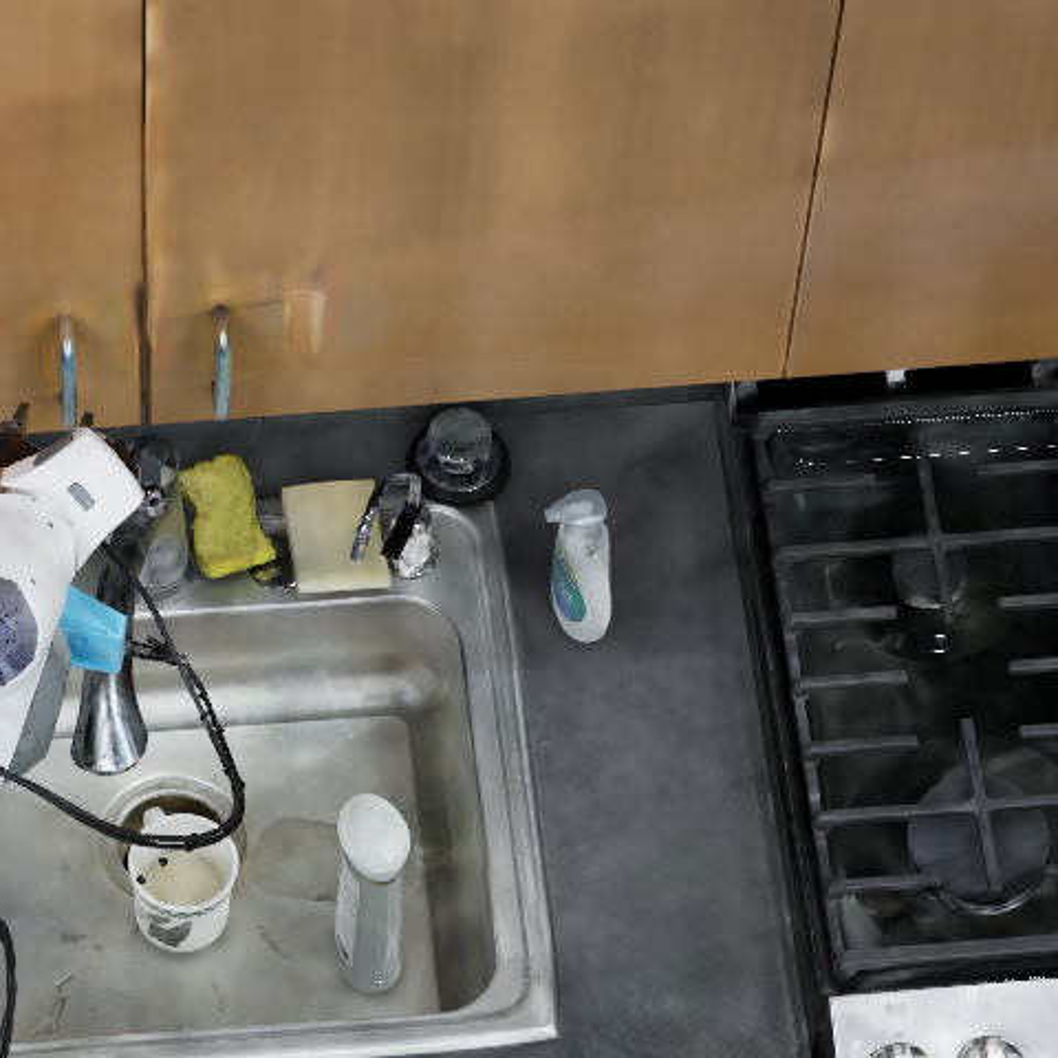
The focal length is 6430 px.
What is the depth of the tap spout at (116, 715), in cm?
479.9
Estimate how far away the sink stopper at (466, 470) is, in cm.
540.1
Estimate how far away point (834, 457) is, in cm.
507.1
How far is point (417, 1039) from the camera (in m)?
4.857
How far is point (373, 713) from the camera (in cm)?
515.0
